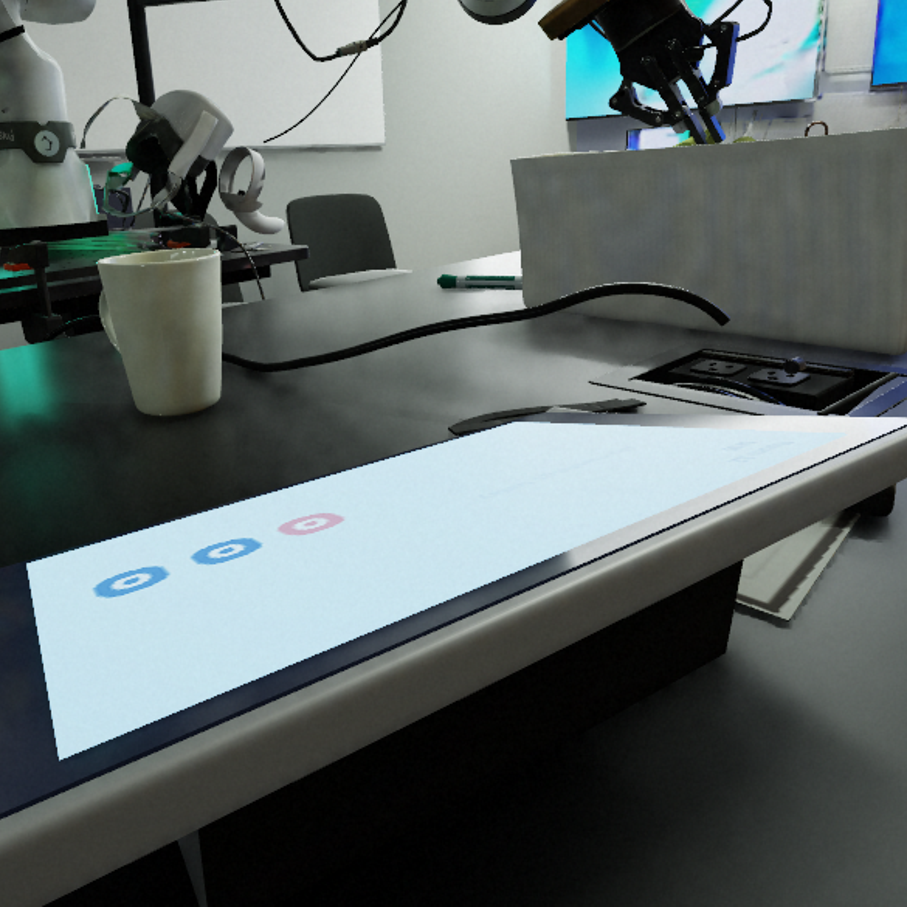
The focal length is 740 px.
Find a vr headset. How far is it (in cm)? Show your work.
Position in the image: (196, 132)
Endpoints: (105, 182), (201, 94)
Size in the image = √((201 - 105)² + (182 - 94)²) = 130 px
Actual size ≈ 19.2 cm
Distance from the camera = focal length × actual size / size in the image = 740 × 19.2 / 130 = 109.3 cm
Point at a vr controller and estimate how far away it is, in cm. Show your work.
Position in the image: (242, 210)
Endpoints: (232, 150), (259, 234)
Size in the image = √((259 - 232)² + (234 - 150)²) = 88 px
Actual size ≈ 14.0 cm
Distance from the camera = focal length × actual size / size in the image = 740 × 14.0 / 88 = 117.7 cm
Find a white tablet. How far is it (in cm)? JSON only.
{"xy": [248, 661], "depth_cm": 13.6}
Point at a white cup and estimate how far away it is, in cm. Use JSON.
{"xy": [185, 349], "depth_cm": 49.4}
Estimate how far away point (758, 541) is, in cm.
17.4
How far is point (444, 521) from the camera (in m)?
0.204
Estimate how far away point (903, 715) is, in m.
0.210
